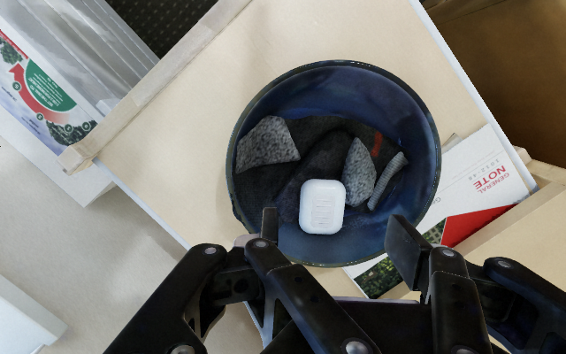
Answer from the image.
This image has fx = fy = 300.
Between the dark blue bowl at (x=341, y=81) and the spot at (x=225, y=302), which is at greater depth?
The dark blue bowl at (x=341, y=81)
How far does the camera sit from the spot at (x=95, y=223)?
42.9 centimetres
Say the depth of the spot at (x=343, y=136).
28.6 centimetres
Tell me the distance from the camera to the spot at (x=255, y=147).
28.4 centimetres
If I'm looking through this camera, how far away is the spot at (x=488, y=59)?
44.0 centimetres
